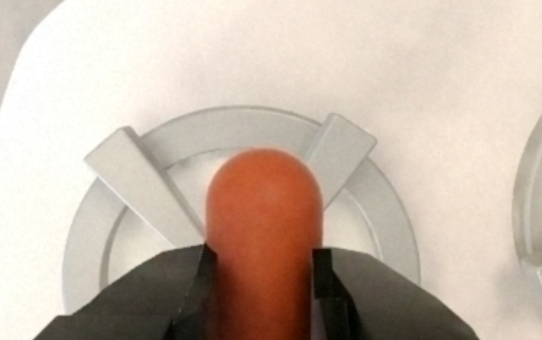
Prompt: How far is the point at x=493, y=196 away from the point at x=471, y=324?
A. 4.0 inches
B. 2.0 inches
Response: B

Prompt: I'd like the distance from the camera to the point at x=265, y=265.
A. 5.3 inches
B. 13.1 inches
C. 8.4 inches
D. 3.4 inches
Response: D

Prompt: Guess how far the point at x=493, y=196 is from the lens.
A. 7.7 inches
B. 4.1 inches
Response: A

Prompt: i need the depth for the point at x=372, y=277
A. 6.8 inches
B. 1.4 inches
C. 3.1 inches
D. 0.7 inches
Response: C

